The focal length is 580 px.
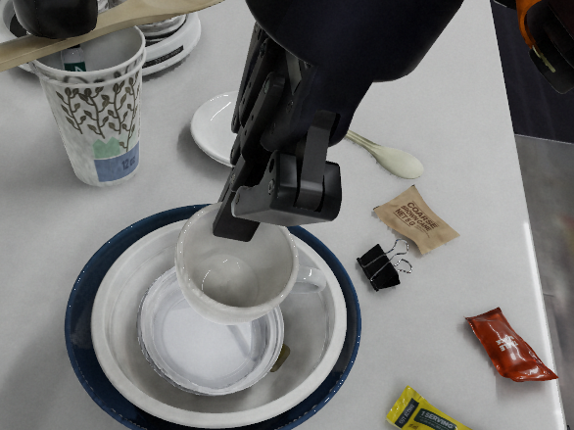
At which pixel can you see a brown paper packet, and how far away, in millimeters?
(418, 221), 505 millimeters

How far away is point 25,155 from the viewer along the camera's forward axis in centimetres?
52.8

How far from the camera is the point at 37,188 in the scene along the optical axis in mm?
499

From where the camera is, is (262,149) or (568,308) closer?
(262,149)

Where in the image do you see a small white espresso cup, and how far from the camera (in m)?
(224, 293), 0.325 m

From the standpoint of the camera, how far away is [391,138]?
1.951ft

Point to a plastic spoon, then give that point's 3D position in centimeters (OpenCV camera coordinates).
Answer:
[406,166], at (11.3, -4.6, 55.3)

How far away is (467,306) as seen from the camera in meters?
0.45

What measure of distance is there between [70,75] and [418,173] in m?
0.32

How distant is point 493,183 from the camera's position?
1.832ft

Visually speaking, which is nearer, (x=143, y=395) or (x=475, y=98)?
(x=143, y=395)

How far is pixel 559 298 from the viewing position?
1.58 meters

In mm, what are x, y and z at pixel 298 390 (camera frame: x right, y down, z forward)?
(6, 97, 318)

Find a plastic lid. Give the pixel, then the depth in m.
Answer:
(184, 349), 0.370 m

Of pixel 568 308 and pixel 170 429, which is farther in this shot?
pixel 568 308

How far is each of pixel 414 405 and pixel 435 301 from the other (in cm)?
9.7

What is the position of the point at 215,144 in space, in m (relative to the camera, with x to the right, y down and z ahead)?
(-0.068, -0.066, 0.549)

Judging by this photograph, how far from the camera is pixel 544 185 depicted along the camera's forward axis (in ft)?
6.29

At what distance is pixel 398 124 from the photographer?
61.3 centimetres

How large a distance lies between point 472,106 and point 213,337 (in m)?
0.42

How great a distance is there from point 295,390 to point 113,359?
4.09 inches
